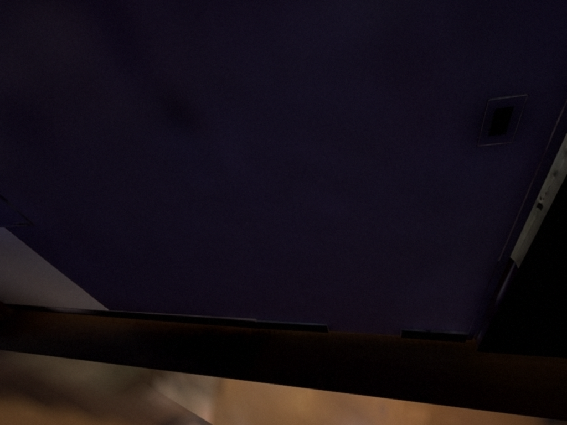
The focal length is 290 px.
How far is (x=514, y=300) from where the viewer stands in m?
1.060

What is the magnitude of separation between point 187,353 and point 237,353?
1.059ft

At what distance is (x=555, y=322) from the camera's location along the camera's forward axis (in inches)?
43.73

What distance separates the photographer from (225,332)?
176.8 centimetres

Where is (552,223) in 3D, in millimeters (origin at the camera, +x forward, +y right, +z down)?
(797, 753, 30)

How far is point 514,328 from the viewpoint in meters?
1.189

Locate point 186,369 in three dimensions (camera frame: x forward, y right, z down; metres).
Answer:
(1.652, -0.563, 0.912)

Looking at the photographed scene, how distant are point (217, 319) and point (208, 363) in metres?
0.242

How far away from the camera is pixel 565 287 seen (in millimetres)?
967

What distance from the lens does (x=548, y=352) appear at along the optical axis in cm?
127.2

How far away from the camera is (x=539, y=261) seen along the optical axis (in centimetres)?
90.5

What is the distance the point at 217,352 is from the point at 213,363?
6.2 cm

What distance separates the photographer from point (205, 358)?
5.492 feet

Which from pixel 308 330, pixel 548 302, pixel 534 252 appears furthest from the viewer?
pixel 308 330

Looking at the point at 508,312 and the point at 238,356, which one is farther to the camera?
the point at 238,356

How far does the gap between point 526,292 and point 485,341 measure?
1.361 ft

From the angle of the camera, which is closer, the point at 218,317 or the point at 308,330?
the point at 308,330
